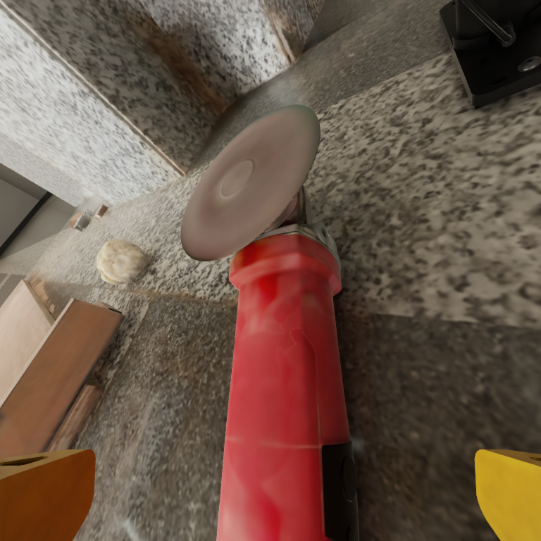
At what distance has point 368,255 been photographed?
20.4 centimetres

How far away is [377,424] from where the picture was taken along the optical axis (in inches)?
5.72

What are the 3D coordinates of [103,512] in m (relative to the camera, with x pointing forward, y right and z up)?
(0.233, -0.161, -0.233)

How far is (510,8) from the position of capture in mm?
198

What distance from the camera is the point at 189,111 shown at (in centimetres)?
60.3

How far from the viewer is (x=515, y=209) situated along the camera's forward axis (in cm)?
15.9

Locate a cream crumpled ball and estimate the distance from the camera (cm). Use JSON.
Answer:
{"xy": [120, 268], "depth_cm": 42.9}

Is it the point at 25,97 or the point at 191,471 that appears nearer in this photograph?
the point at 191,471

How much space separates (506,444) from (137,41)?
79.0 cm

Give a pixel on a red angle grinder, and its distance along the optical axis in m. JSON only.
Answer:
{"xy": [275, 270], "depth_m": 0.155}

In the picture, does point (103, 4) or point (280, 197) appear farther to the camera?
point (103, 4)

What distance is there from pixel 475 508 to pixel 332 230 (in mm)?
200

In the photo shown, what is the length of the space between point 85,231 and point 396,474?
1259 millimetres

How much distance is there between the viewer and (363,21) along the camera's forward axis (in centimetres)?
43.7

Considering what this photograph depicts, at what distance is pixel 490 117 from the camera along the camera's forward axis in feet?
0.659

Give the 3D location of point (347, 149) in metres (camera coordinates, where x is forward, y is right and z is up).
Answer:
(0.287, 0.092, 0.144)

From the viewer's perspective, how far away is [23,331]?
0.688 m

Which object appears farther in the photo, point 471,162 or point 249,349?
point 471,162

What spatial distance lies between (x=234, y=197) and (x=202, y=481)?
0.721ft
